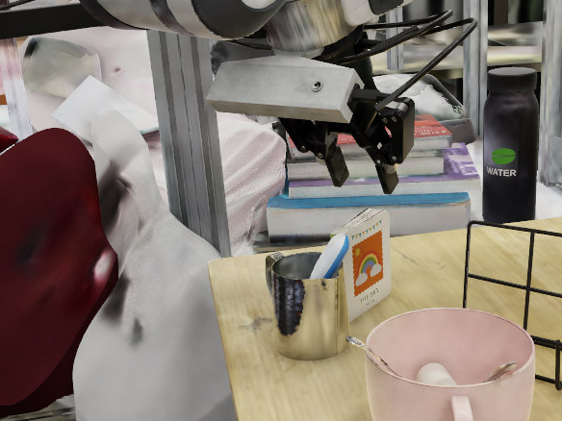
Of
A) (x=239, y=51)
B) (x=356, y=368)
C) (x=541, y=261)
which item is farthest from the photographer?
(x=239, y=51)

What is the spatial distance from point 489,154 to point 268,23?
0.621 meters

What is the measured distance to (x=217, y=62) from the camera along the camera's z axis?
138.2cm

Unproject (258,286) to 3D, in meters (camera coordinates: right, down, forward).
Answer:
(-0.026, 0.089, 0.978)

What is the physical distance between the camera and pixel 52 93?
1.404 metres

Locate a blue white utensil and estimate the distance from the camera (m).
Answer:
(336, 244), 0.792 m

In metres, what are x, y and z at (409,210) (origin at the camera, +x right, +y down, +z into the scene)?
(0.181, 0.001, 1.183)

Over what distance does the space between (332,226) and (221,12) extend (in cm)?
64.4

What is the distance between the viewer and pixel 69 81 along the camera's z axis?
4.548ft

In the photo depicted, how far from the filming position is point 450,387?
0.569m

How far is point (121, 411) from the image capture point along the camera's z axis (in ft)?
3.676

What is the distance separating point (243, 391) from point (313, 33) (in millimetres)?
321

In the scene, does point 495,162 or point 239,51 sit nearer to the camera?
point 495,162

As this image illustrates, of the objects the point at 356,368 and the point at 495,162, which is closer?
the point at 356,368

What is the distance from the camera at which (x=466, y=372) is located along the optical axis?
695mm

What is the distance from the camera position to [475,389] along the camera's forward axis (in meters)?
0.569

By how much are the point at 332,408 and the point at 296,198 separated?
0.550m

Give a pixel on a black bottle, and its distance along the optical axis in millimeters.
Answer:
(519, 98), 1188 millimeters

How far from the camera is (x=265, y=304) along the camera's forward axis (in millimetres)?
931
